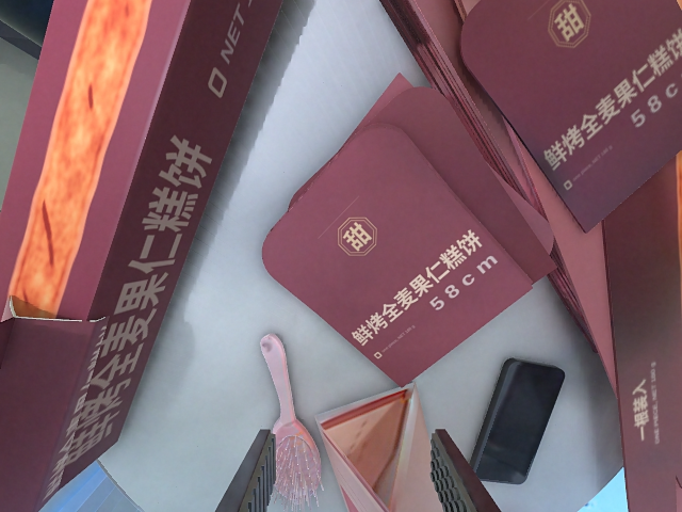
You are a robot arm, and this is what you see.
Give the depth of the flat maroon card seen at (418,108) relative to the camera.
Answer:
16.5 cm
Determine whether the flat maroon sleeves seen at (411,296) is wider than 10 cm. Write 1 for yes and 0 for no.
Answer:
1
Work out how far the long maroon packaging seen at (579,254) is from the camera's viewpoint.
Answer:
19.3 cm
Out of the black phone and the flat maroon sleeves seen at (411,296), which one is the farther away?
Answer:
the black phone
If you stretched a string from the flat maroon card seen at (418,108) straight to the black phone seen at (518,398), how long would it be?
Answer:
30.7 cm
